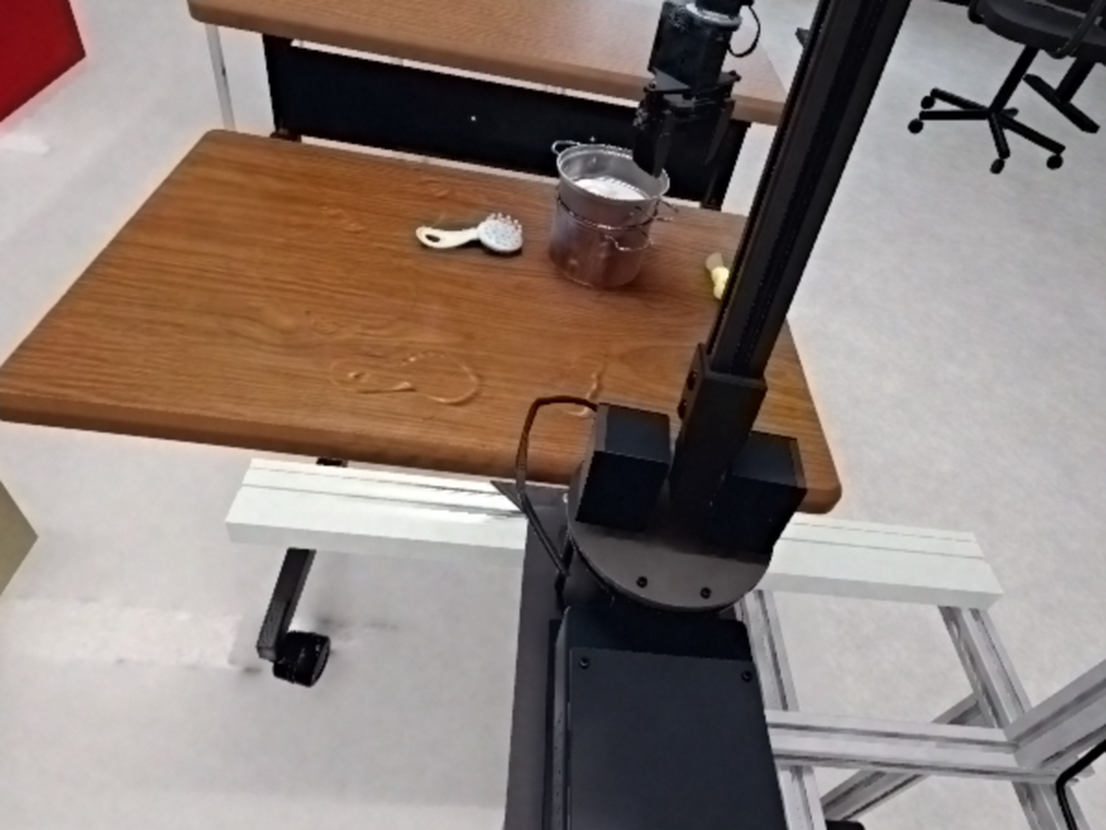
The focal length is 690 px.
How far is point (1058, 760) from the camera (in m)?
0.356
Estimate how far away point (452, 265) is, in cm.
63.7
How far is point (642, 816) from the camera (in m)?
0.263
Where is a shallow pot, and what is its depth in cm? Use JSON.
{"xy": [616, 187], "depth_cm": 65.6}
